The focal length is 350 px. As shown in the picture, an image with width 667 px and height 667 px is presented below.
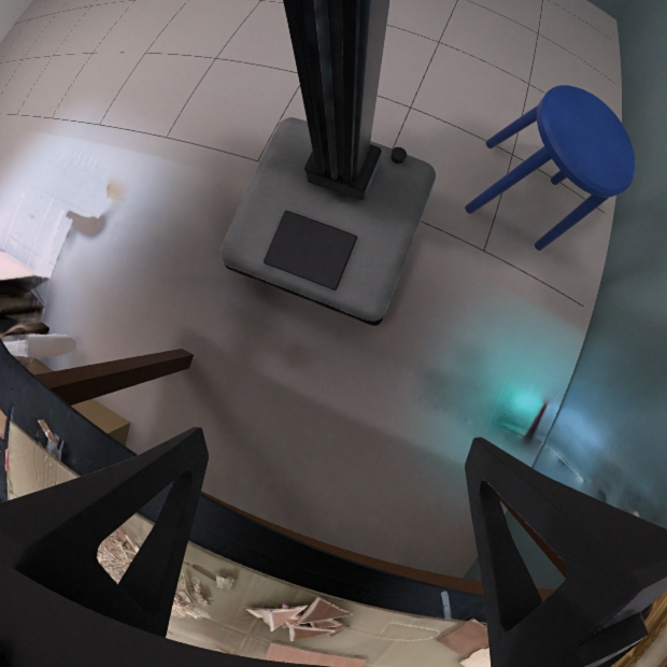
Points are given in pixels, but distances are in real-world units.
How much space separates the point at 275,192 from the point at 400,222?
0.33m

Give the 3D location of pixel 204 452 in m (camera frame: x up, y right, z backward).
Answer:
(-0.040, -0.044, -0.109)

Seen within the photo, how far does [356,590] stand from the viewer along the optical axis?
11.78 inches

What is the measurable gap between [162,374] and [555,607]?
3.286ft

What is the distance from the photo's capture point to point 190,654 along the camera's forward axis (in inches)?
1.05

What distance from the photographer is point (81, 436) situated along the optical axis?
302mm

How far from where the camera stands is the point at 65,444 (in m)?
0.30

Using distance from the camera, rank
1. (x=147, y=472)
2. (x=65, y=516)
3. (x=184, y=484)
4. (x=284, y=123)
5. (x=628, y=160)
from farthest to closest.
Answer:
(x=284, y=123) → (x=628, y=160) → (x=184, y=484) → (x=147, y=472) → (x=65, y=516)

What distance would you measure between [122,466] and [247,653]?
446 mm

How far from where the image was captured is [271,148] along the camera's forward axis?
85.4cm

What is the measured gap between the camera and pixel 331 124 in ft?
1.70

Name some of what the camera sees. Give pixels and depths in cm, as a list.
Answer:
- brown board (468,634): 29.1 cm

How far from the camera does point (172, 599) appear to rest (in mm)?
75

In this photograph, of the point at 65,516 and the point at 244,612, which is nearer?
the point at 65,516

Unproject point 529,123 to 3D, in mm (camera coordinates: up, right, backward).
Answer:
(595, 561, -760)

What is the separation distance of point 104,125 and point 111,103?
11.3 cm

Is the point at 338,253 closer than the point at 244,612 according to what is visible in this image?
No

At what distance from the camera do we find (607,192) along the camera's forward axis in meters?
0.58
